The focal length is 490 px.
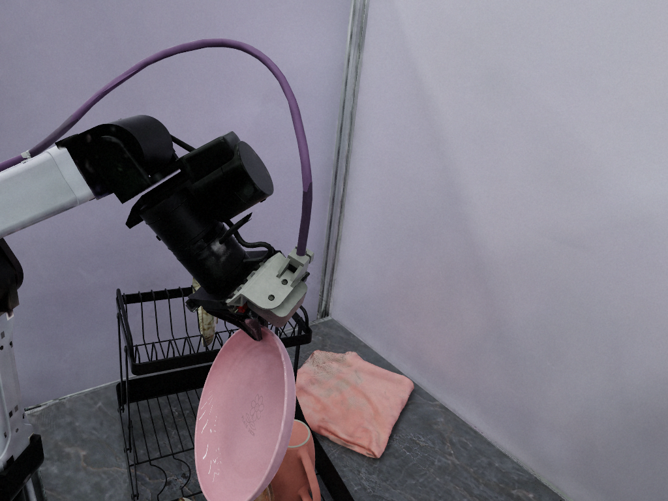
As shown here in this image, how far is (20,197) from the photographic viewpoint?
454 mm

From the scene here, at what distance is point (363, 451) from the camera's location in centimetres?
87.1

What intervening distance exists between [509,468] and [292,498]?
16.08 inches

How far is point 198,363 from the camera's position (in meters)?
0.682

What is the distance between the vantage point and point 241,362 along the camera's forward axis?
620 mm

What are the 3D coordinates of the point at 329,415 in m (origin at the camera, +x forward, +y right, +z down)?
(0.925, -0.009, 0.312)

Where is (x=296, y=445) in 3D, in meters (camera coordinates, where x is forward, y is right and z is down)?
(0.703, -0.054, 0.281)

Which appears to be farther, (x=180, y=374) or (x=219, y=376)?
(x=180, y=374)

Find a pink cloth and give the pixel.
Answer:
(346, 413)

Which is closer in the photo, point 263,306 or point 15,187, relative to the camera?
point 263,306

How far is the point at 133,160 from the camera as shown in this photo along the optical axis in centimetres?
41.9

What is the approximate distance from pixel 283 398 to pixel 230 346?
0.126 m

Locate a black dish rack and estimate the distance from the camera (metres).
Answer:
[158, 387], 0.911 metres

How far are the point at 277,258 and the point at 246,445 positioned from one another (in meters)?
0.246

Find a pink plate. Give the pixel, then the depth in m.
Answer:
(237,444), 0.573 m

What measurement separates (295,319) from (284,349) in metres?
0.296

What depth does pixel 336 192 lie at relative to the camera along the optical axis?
1187 mm

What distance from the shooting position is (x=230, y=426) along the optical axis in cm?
59.8

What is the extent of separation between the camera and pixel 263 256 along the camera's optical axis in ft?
1.607

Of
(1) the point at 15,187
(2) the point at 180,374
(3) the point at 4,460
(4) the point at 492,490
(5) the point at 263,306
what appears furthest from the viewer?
(2) the point at 180,374
